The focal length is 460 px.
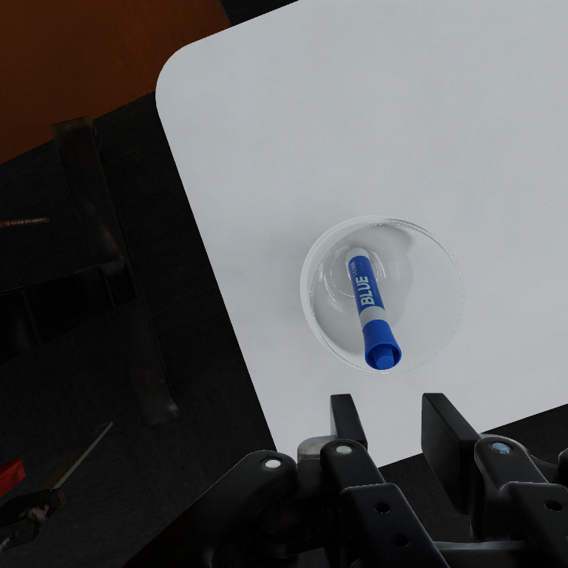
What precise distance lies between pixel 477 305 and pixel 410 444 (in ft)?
0.410

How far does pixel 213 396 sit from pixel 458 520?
63.9cm

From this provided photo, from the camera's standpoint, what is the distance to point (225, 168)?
13.56 inches

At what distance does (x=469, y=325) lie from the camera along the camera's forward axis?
0.363 metres

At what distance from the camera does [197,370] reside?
1020mm

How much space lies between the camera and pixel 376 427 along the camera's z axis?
0.375m

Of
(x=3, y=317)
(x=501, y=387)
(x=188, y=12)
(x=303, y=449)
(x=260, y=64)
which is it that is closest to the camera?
(x=303, y=449)

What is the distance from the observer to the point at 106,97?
0.934 metres

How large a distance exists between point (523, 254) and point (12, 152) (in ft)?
3.217

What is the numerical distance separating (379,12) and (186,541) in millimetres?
353

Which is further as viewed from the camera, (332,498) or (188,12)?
(188,12)

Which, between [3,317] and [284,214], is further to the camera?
[3,317]

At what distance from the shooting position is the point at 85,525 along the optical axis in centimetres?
107.4

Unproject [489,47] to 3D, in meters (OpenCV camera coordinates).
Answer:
(0.148, -0.170, 0.333)

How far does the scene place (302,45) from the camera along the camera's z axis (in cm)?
33.2

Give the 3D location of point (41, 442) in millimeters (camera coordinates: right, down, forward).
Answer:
(-546, 358, 1044)

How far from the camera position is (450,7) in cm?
32.9
